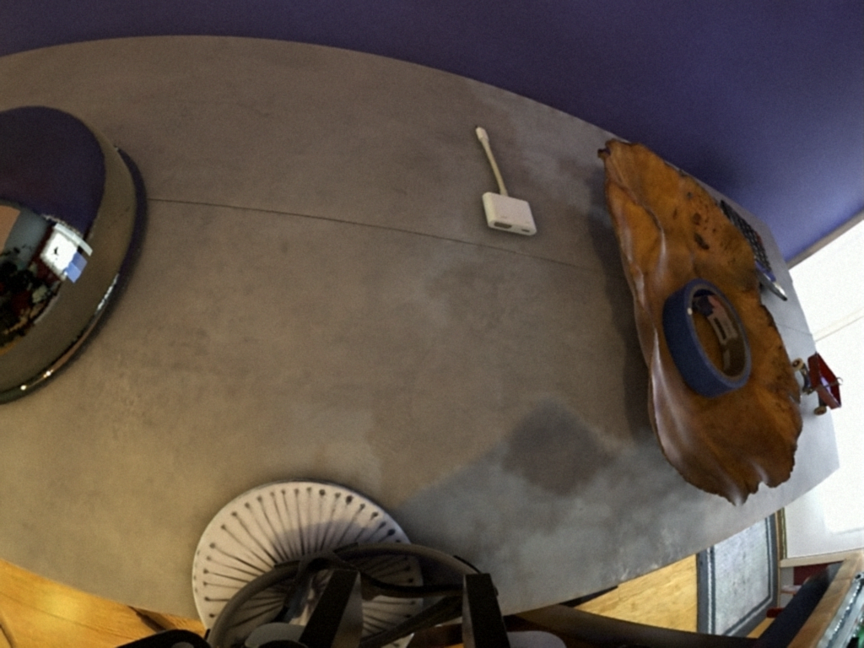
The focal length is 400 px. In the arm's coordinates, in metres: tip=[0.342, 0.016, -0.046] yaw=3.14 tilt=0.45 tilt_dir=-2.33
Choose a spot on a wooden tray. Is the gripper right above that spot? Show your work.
Wooden tray: pixel (649, 191)
Going straight down, the gripper lands at: (386, 578)
Offset right in the image ≈ 0.234 m
Offset up in the image ≈ 0.275 m
Image right, in the arm's axes = (cos(yaw), sin(yaw)) = (cos(3.14), sin(3.14)) = (-1.000, 0.002)
Image up, in the arm's axes = (-sin(yaw), cos(yaw)) = (-0.002, -1.000)
Move = offset right × image right + offset up × image up = 0.234 × (-1.000, 0.002) + 0.275 × (-0.002, -1.000) = (-0.235, -0.275) m
Target = tip + move = (0.342, 0.016) + (-0.235, -0.275) = (0.107, -0.259) m
Distance to move = √((-0.235)² + (-0.275)²) = 0.362 m
Lined up (within 0.02 m)? 0.362 ≥ 0.02, so no
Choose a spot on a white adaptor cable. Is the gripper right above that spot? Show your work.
White adaptor cable: pixel (510, 217)
Going straight down, the gripper lands at: (386, 578)
Offset right in the image ≈ 0.084 m
Offset up in the image ≈ 0.208 m
Image right, in the arm's axes = (cos(yaw), sin(yaw)) = (cos(3.14), sin(3.14)) = (-1.000, 0.002)
Image up, in the arm's axes = (-sin(yaw), cos(yaw)) = (-0.002, -1.000)
Move = offset right × image right + offset up × image up = 0.084 × (-1.000, 0.002) + 0.208 × (-0.002, -1.000) = (-0.084, -0.208) m
Target = tip + move = (0.342, 0.016) + (-0.084, -0.208) = (0.258, -0.192) m
Distance to move = √((-0.084)² + (-0.208)²) = 0.224 m
Lined up (within 0.02 m)? 0.224 ≥ 0.02, so no
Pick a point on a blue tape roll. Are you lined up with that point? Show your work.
Blue tape roll: pixel (695, 375)
Going straight down, the gripper lands at: (386, 578)
Offset right in the image ≈ 0.222 m
Offset up in the image ≈ 0.099 m
Image right, in the arm's axes = (cos(yaw), sin(yaw)) = (cos(3.14), sin(3.14)) = (-1.000, 0.002)
Image up, in the arm's axes = (-sin(yaw), cos(yaw)) = (-0.002, -1.000)
Move = offset right × image right + offset up × image up = 0.222 × (-1.000, 0.002) + 0.099 × (-0.002, -1.000) = (-0.222, -0.099) m
Target = tip + move = (0.342, 0.016) + (-0.222, -0.099) = (0.120, -0.083) m
Distance to move = √((-0.222)² + (-0.099)²) = 0.243 m
Lined up (within 0.02 m)? 0.243 ≥ 0.02, so no
